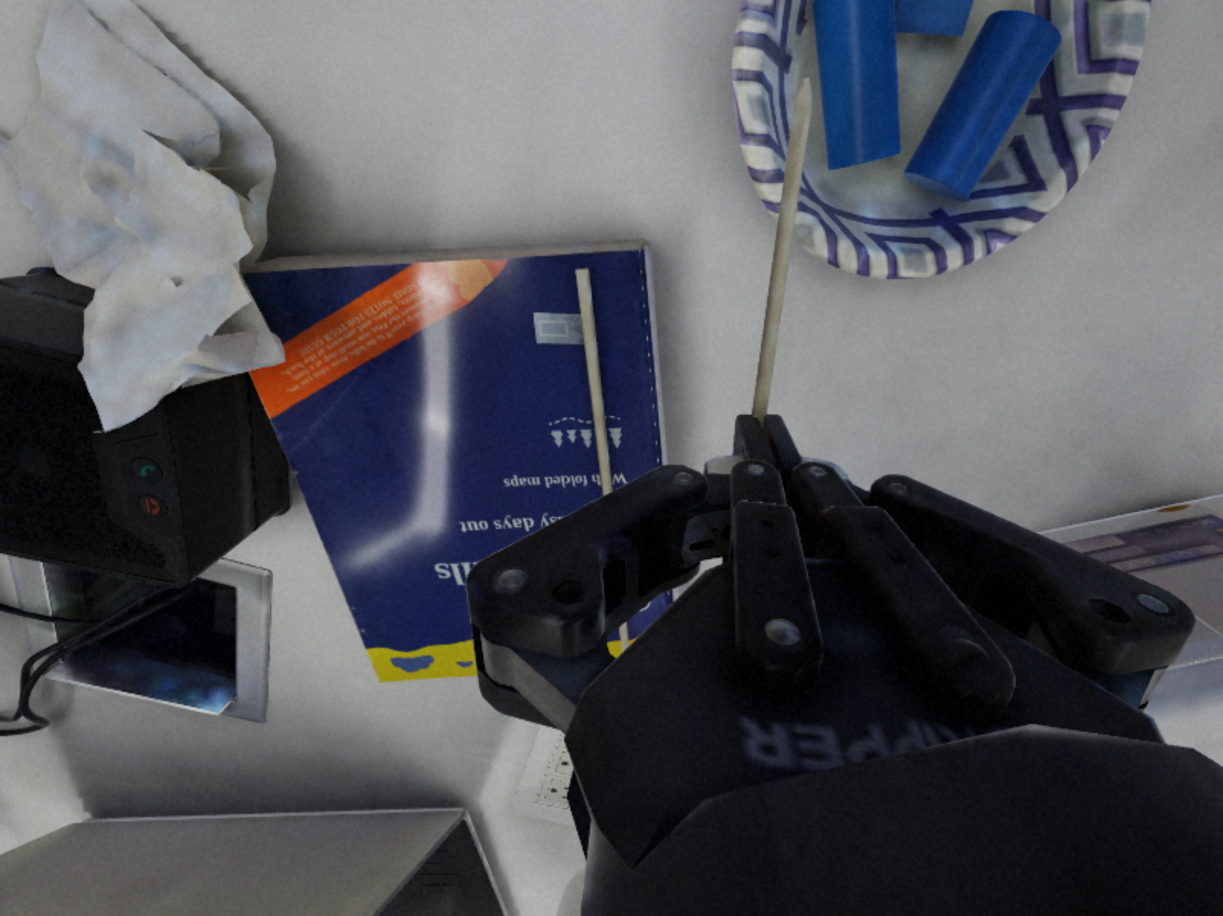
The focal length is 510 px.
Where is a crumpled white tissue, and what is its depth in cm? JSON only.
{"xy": [173, 186], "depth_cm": 19.6}
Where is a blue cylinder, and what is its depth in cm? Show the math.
Location: (868, 98)
Edges: (818, 73), (896, 67)
Apparent size = sqrt((896 - 818)^2 + (73 - 67)^2) = 78 px
Real size: about 2.9 cm
Depth = focal length * real size / apparent size = 510 * 2.9 / 78 = 19.0 cm
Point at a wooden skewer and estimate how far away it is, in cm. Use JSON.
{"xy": [772, 325], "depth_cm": 15.2}
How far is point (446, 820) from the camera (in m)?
0.42
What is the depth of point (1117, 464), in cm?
30.1
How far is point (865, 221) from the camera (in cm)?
23.2
